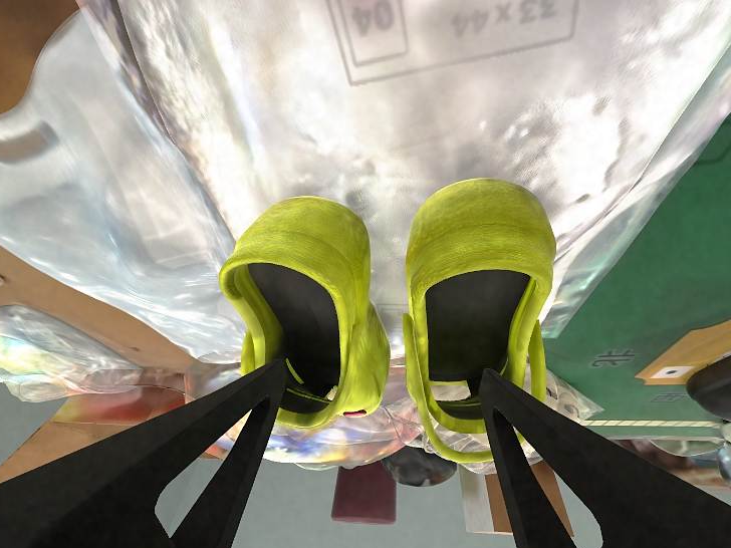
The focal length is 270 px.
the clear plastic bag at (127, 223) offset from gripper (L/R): left by 23.2 centimetres
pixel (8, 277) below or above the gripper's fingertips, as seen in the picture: above
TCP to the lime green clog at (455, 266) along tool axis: 4.1 centimetres
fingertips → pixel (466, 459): 10.5 centimetres
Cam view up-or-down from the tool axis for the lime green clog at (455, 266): up
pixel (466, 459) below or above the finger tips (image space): below
